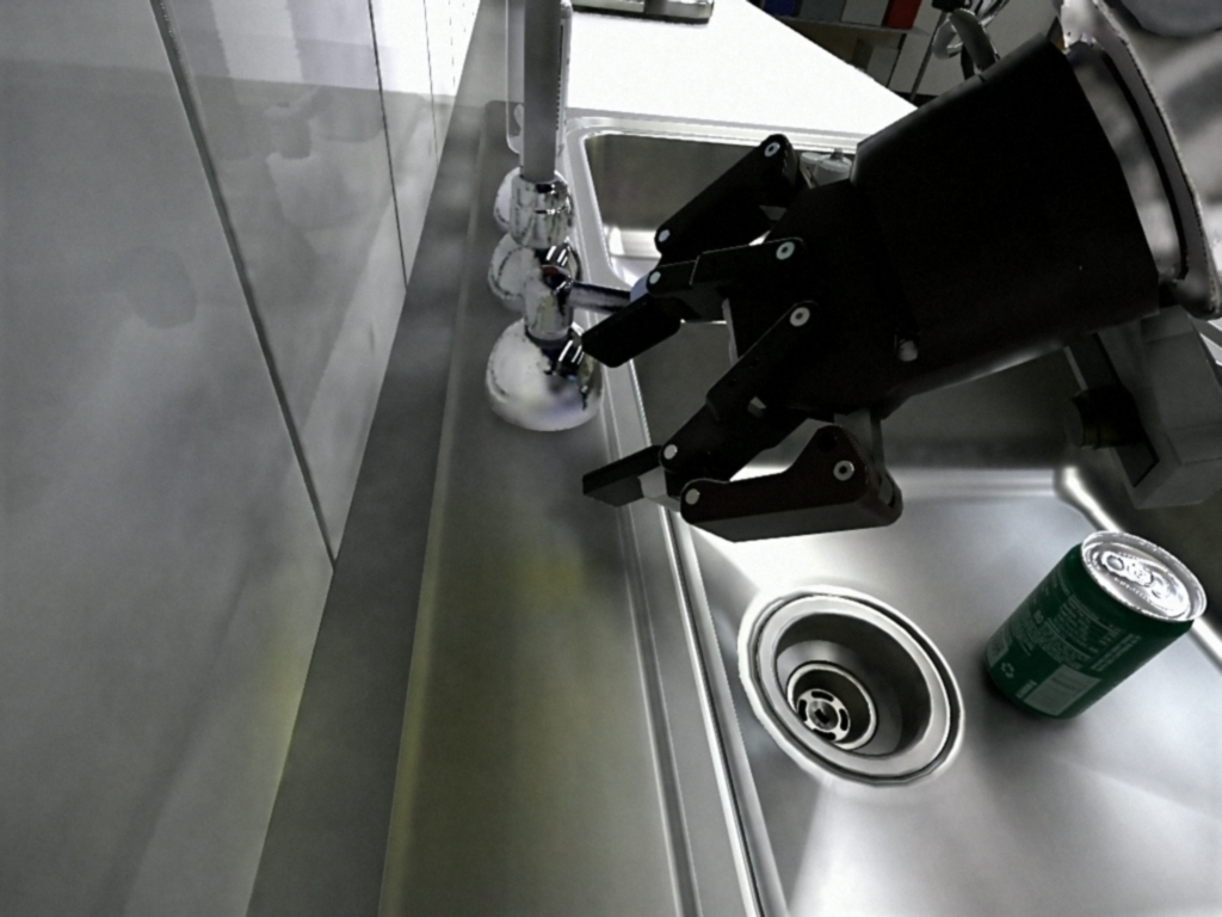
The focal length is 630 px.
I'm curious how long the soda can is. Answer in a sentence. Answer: Based on the photo, the length of the soda can is estimated at 11.2 centimeters.
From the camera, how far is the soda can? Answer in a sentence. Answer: Along the camera's viewing axis, the soda can is 33.1 centimeters out.
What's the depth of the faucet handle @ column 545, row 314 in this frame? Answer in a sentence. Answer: The camera depth at the faucet handle @ column 545, row 314 is 27.1 centimeters.
